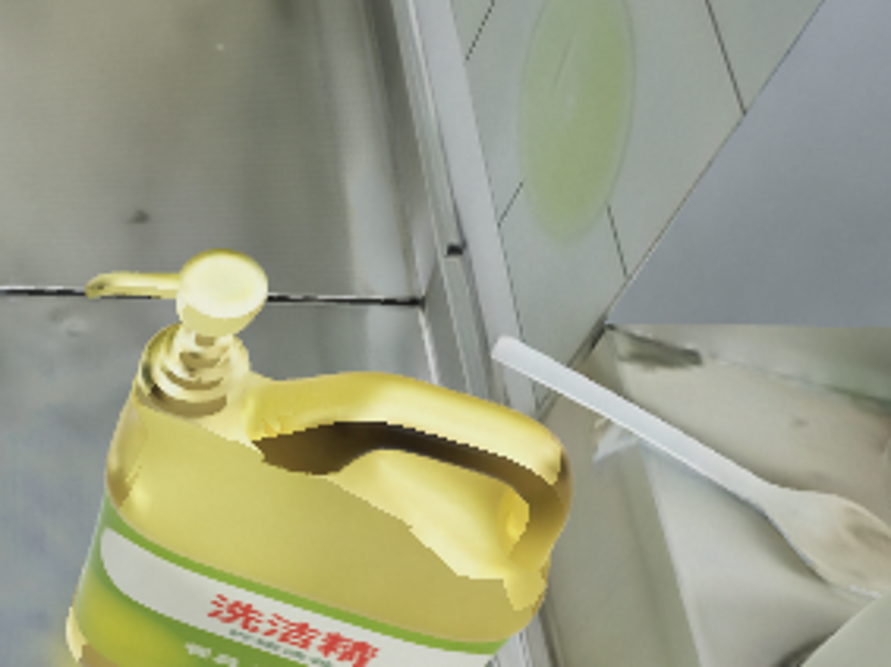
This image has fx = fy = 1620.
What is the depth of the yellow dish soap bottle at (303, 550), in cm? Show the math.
Actual size ≈ 15.0 cm
Edges: (104, 489), (528, 620)
Size in the image = √((528 - 104)² + (620 - 489)²) = 444 px
Distance from the camera = focal length · actual size / size in the image = 1620 · 15.0 / 444 = 54.7 cm
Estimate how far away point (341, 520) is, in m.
0.54
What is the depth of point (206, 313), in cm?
48.7
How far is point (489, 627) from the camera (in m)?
0.54
